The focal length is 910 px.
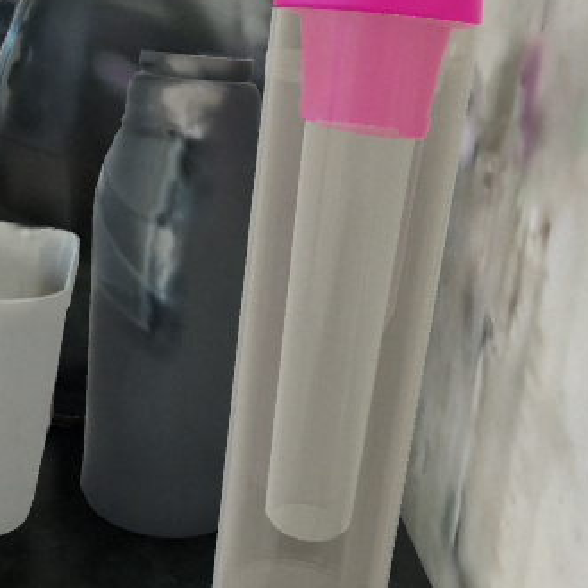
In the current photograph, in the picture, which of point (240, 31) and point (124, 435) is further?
point (240, 31)

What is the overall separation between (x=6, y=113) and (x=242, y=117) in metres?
0.20

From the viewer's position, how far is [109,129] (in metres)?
0.55

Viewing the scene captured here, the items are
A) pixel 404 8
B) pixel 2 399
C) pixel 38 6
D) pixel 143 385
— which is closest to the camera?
pixel 404 8

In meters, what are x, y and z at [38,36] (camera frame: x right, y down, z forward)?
(-0.158, -0.160, 0.545)

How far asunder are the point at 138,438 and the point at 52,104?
225 mm

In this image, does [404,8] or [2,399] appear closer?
[404,8]

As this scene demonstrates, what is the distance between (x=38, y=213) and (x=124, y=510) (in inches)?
7.99

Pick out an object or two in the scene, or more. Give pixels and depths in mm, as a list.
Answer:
- bottle [349, 106]: 325 mm

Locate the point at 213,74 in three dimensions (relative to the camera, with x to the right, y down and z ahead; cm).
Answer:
(-3.8, -10.4, 42.3)

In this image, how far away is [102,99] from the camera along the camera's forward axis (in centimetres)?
54.5

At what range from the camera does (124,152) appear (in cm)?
43.2

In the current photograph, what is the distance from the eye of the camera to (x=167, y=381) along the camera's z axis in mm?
439

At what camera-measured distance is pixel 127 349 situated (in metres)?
0.44

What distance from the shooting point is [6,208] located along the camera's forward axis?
564mm

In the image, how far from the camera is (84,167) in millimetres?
550

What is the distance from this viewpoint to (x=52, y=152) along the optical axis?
0.55m

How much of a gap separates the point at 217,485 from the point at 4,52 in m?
0.31
